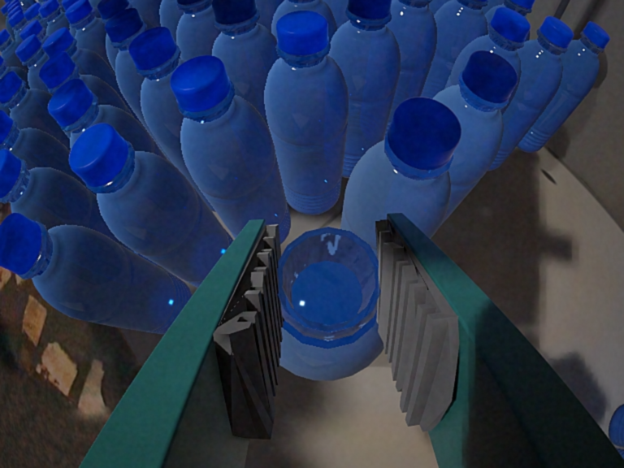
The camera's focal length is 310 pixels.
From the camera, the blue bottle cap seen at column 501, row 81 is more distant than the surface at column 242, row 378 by 8.4 centimeters.
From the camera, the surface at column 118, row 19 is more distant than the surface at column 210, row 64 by 3.1 centimeters.
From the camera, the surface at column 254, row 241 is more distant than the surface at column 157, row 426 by 4.1 centimeters.
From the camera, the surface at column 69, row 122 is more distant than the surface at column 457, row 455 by 10.7 centimeters.
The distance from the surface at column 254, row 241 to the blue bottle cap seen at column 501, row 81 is 14.0 centimeters.
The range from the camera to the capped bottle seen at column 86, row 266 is 13.8 centimeters.
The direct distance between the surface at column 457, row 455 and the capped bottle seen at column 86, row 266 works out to 17.7 centimeters.
